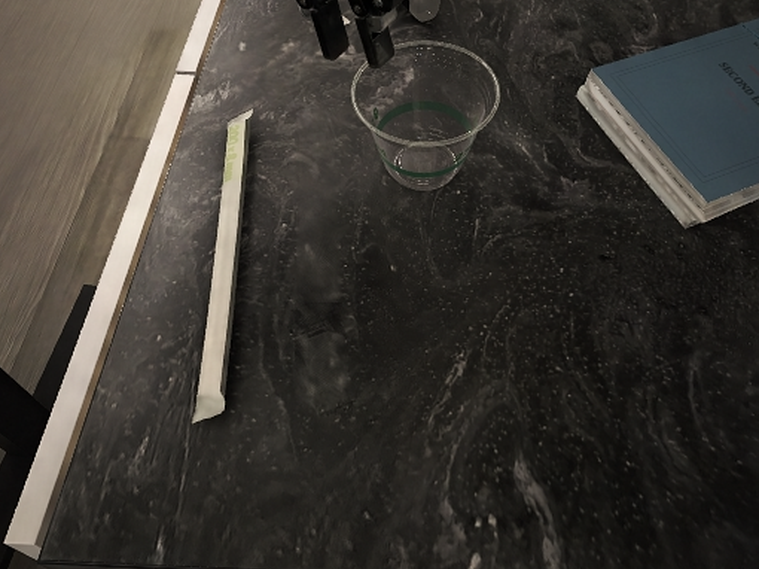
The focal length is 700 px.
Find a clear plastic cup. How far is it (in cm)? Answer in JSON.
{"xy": [436, 161], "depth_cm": 47.4}
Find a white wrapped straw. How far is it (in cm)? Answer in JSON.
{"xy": [238, 139], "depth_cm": 51.8}
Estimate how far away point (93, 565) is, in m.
0.364
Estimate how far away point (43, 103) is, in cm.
172.8
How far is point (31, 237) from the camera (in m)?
1.503
